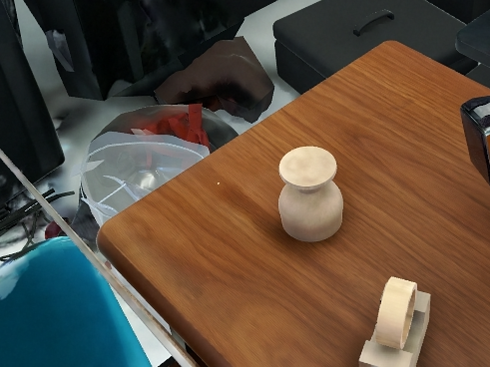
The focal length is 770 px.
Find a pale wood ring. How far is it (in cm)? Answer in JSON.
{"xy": [401, 294], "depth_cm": 45.1}
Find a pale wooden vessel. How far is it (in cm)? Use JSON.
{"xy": [301, 199], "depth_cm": 55.3}
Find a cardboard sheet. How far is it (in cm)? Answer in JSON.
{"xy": [176, 350], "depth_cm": 33.0}
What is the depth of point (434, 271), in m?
0.539
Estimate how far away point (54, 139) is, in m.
1.666
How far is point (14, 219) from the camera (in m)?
1.563
